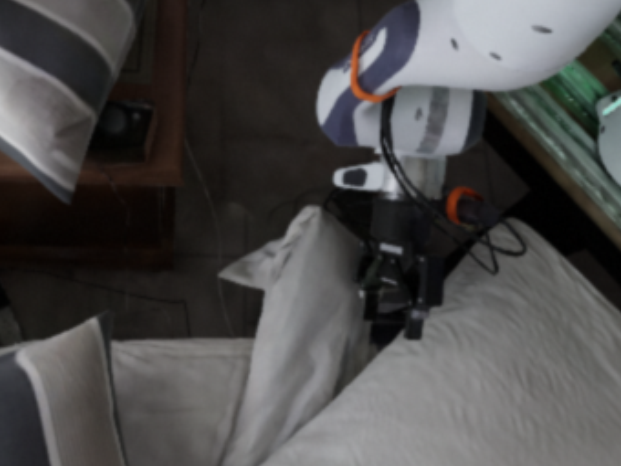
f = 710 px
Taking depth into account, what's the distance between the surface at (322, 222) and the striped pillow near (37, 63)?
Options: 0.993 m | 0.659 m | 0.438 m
0.438 m
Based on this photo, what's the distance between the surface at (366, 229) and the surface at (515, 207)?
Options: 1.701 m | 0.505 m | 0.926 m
0.505 m
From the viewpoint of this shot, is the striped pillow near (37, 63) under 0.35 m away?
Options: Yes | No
No
